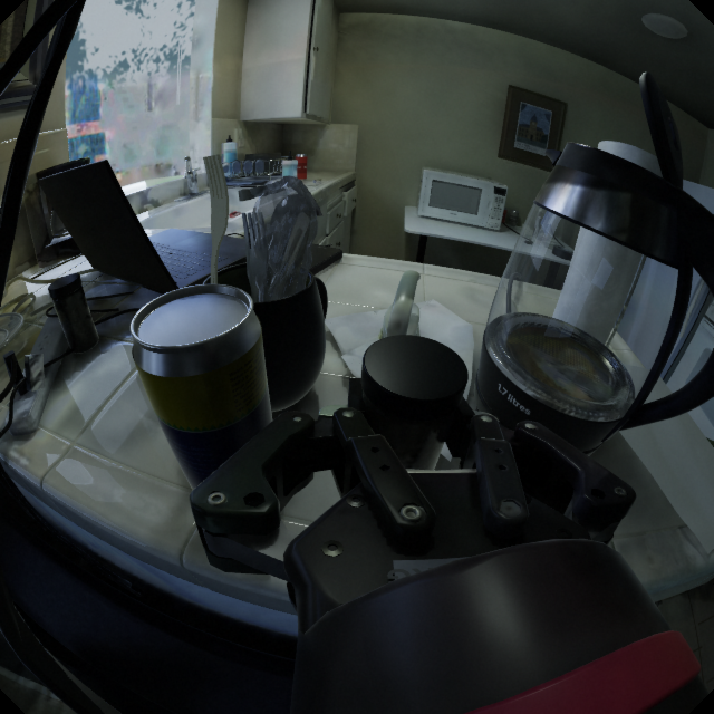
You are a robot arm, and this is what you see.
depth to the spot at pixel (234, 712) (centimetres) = 24
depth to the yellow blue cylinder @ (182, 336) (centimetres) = 11
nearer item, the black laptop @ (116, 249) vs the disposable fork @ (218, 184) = disposable fork
